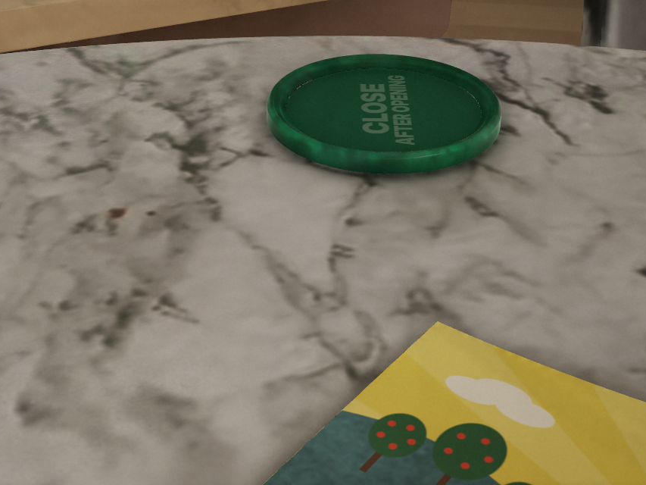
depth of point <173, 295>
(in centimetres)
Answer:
25.9 centimeters
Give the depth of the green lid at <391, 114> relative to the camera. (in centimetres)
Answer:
34.4 centimeters
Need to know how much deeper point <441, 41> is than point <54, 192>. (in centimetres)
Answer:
11.2 centimeters
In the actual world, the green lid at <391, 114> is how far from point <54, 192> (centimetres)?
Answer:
12.4 centimeters
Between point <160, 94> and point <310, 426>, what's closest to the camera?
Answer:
Point <310, 426>
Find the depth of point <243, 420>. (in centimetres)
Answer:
21.8 centimeters
